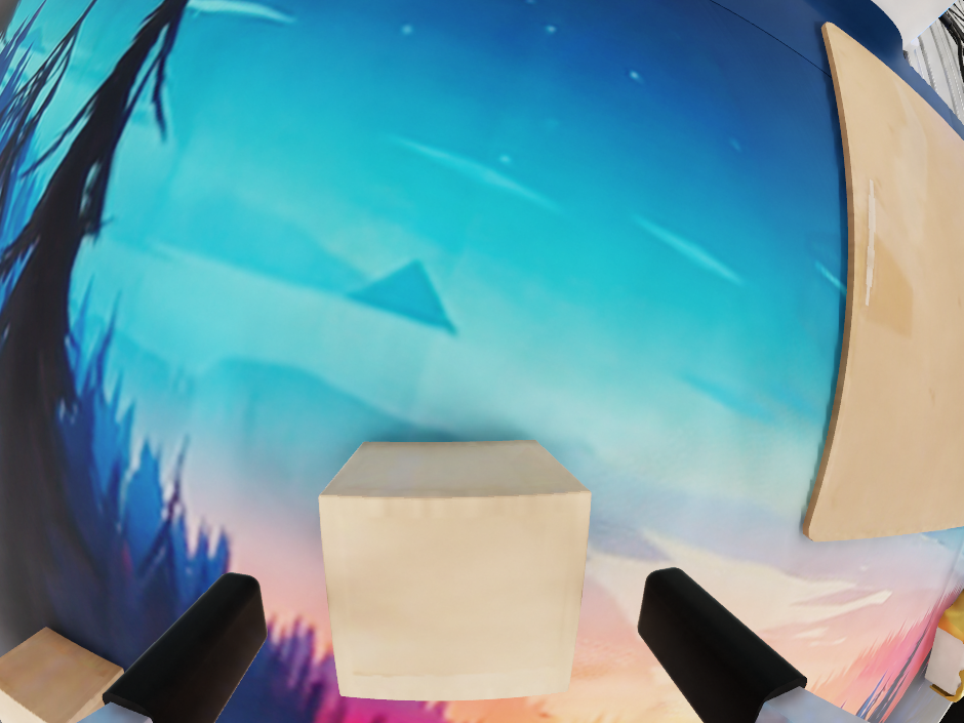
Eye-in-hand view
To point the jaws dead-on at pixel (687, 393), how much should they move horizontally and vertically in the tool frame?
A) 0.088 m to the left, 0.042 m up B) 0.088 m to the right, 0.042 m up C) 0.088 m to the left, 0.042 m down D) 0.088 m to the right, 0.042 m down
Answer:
B
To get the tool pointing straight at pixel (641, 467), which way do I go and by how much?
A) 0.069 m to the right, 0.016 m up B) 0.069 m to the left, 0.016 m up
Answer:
A
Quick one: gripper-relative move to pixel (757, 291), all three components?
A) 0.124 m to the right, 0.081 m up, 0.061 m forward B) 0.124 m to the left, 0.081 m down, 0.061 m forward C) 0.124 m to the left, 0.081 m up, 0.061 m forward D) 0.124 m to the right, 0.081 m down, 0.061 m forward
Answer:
A
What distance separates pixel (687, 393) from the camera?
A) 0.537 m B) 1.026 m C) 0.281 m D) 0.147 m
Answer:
D
